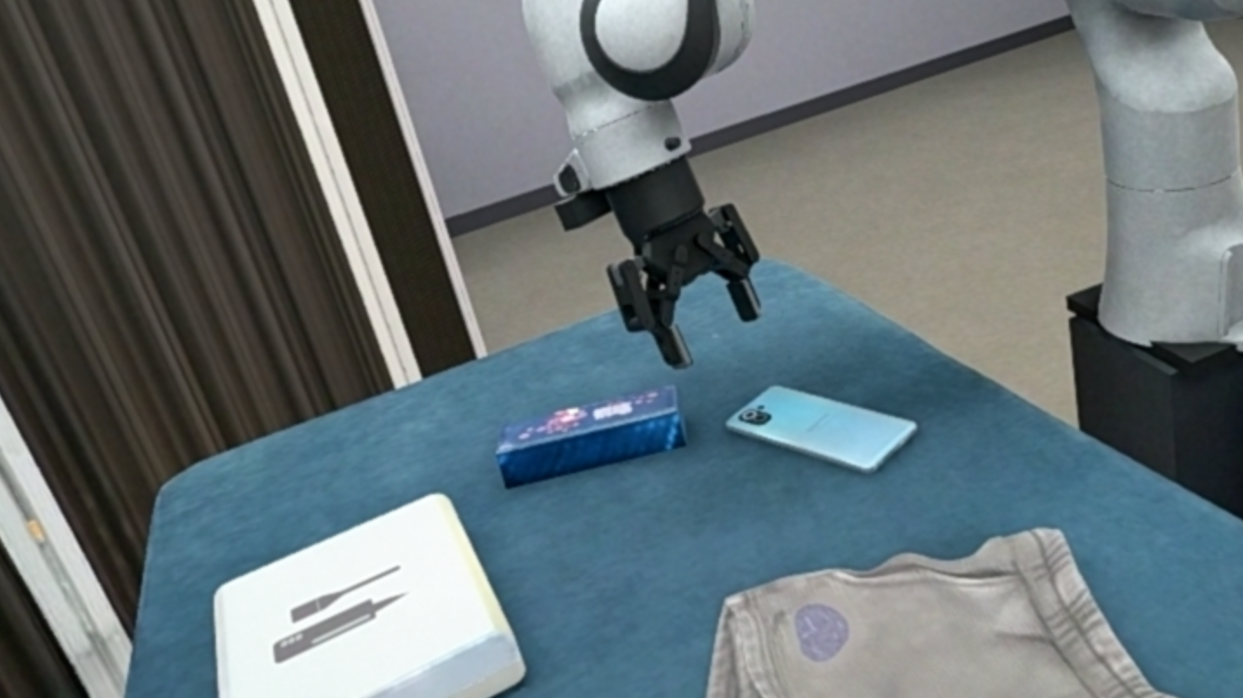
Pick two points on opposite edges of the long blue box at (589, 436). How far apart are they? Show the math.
True size ≈ 16.4 cm
Endpoints: (497, 458), (683, 415)
Size in the image = √((683 − 497)² + (458 − 415)²) = 191 px
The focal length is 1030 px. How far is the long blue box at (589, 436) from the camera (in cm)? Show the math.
Distance from the camera = focal length × true size ÷ size in the image = 1030 × 16.4 ÷ 191 = 88.4 cm
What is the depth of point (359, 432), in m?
1.051
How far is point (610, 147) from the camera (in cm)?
81.9
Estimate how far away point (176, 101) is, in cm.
137.9
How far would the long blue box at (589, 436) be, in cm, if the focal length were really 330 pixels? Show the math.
Distance from the camera = focal length × true size ÷ size in the image = 330 × 16.4 ÷ 191 = 28.3 cm
